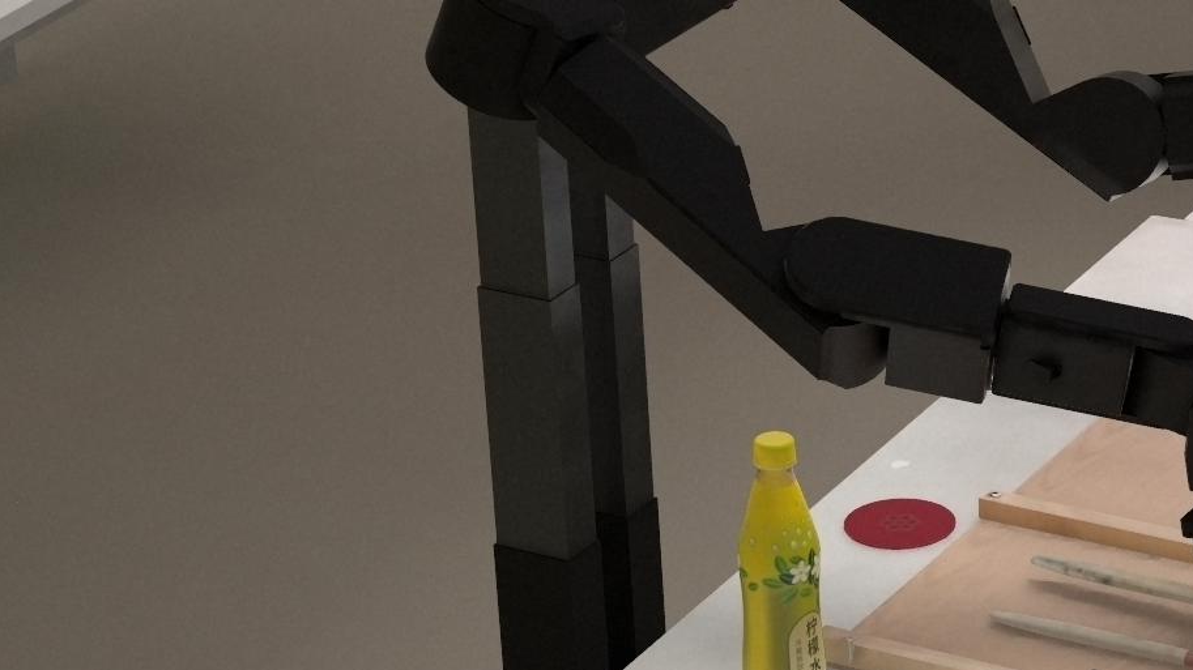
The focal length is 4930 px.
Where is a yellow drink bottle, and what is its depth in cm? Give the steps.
Location: (772, 542)
Edge pixels: (742, 592), (819, 587)
Size in the image = √((819 − 742)² + (592 − 587)²) = 77 px
True size ≈ 5.8 cm
Depth = focal length × true size ÷ size in the image = 4930 × 5.8 ÷ 77 = 371.4 cm
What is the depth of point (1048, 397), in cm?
374.1
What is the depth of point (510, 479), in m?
4.290
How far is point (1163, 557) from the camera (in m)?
3.919
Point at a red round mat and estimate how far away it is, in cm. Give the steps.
Location: (872, 526)
Edge pixels: (844, 524), (955, 524)
Size in the image = 955 − 844 = 111 px
True size ≈ 9.0 cm
Depth = focal length × true size ÷ size in the image = 4930 × 9.0 ÷ 111 = 399.7 cm
